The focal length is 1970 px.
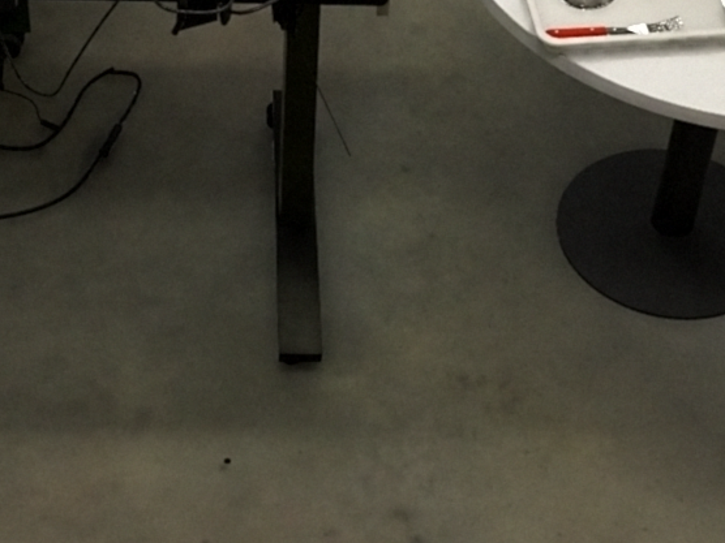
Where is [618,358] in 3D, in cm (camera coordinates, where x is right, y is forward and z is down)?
(42.5, 328.7, 14.5)

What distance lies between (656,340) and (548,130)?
51.3 centimetres

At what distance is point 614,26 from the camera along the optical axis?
274.1 cm

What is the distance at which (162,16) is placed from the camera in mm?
3780

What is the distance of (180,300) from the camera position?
3315mm

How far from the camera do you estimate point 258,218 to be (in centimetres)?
344.8

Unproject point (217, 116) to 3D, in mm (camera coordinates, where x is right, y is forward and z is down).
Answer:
(-266, 3608, -284)

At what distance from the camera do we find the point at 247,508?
304.8 centimetres

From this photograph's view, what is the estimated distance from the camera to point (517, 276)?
3.39 metres

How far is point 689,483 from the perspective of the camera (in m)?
3.13

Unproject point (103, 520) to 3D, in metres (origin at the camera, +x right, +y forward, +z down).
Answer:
(-0.395, 3.018, 0.380)

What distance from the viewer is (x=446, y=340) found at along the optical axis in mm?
3291

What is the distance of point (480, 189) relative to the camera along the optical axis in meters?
3.52
